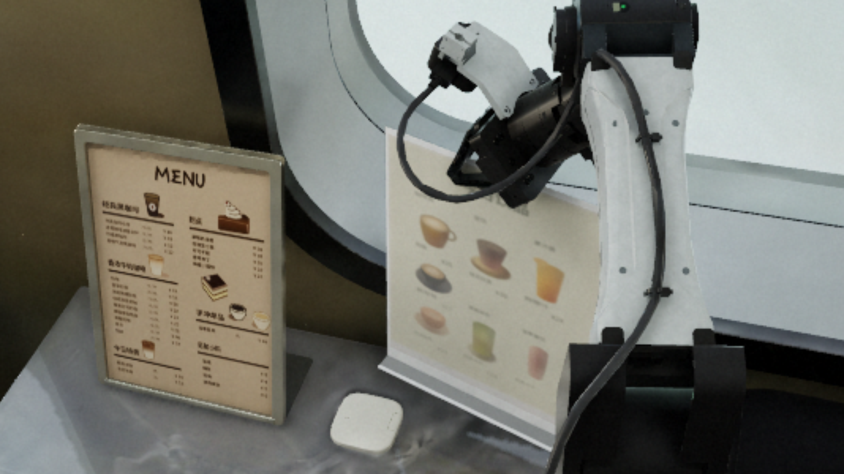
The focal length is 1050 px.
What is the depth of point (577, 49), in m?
0.66
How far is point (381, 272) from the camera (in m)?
1.09
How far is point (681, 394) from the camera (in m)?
0.61
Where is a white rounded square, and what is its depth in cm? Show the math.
Position in the image: (348, 428)
Endpoints: (336, 413), (398, 433)
Apparent span = sqrt((398 - 336)^2 + (433 - 413)^2) = 65 px
Physical span ≈ 6.9 cm
Depth = focal length * physical span / apparent span = 1050 * 6.9 / 65 = 111.5 cm
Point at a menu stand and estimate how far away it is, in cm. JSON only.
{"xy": [187, 256], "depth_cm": 106.3}
